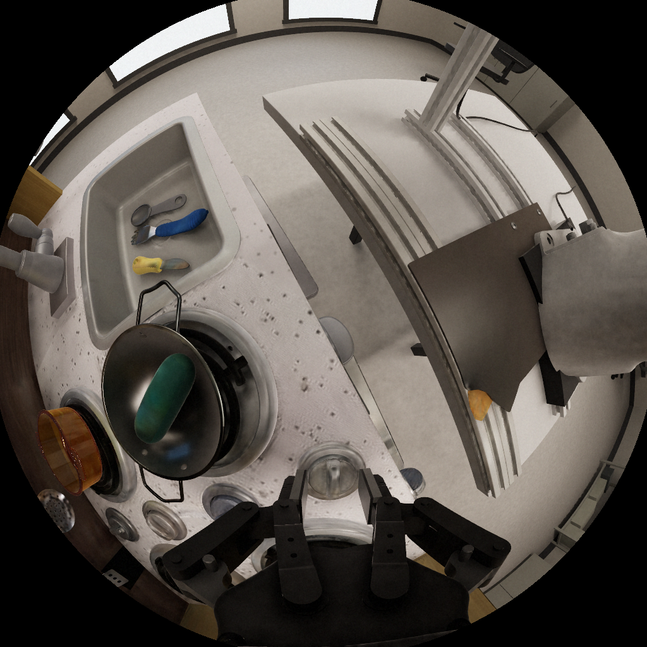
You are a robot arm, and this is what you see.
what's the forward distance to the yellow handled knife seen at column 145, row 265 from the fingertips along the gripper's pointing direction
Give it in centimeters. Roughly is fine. 6 cm
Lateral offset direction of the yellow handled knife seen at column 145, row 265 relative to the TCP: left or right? Left
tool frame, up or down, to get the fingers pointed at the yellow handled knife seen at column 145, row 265 Up
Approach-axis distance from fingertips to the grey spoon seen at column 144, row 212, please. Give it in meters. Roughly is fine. 0.07 m
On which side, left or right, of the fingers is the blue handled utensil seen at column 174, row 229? Left
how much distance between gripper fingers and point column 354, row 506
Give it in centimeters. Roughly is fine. 6 cm
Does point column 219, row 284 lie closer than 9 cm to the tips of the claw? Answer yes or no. No
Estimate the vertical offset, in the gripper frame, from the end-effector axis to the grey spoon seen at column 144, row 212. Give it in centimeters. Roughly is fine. 27 cm up
